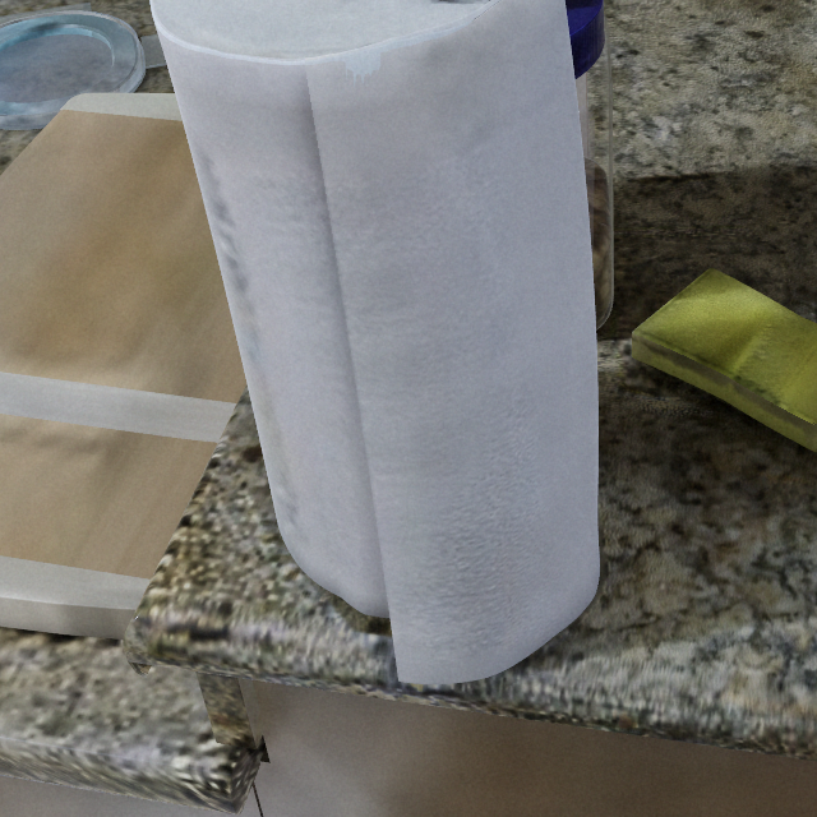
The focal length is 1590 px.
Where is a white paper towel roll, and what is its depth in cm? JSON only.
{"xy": [458, 254], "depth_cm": 57.1}
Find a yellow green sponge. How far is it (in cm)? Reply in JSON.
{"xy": [780, 384], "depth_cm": 78.2}
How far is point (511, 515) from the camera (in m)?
0.644
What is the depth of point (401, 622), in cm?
66.4
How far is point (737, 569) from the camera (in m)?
0.721
